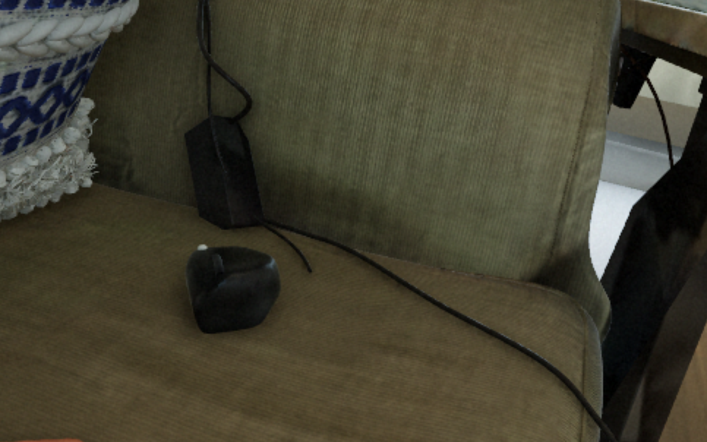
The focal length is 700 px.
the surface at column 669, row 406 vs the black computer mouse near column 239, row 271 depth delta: 26.8 centimeters.
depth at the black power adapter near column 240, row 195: 68.8 centimeters.
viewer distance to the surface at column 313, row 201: 71.0 centimeters.
